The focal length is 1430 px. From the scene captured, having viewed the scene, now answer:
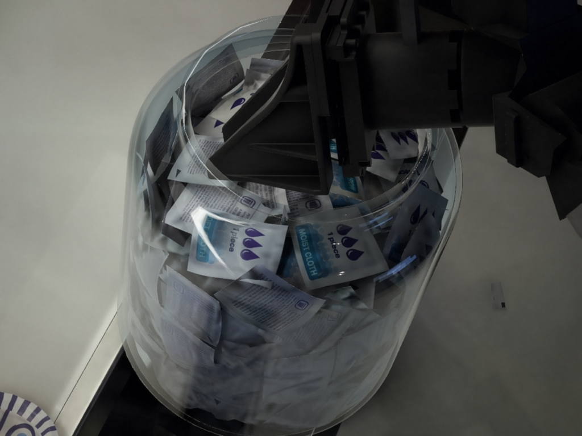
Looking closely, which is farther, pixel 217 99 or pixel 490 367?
pixel 490 367

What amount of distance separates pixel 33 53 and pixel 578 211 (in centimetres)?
58.8

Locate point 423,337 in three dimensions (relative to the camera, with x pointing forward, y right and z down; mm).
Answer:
(1094, 102, 92)

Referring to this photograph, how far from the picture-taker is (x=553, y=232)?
1.16m

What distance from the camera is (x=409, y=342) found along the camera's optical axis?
3.575ft

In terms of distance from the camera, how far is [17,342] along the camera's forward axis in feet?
3.43

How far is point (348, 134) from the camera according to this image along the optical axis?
0.82 metres

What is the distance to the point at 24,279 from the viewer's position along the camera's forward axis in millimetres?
1075

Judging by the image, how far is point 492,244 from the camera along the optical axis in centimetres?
114.9

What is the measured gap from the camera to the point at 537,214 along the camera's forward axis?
1.17 m

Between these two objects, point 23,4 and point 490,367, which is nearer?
point 490,367

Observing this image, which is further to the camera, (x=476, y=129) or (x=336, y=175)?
(x=476, y=129)

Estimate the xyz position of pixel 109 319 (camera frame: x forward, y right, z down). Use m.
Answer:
(1.066, -0.136, 0.076)

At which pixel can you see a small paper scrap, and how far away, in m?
[496,287], 1.125 m

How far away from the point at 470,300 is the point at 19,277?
348 mm

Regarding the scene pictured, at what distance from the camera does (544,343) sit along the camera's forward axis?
110.5 cm

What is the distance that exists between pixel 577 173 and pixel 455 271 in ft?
1.29

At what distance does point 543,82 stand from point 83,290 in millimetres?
438
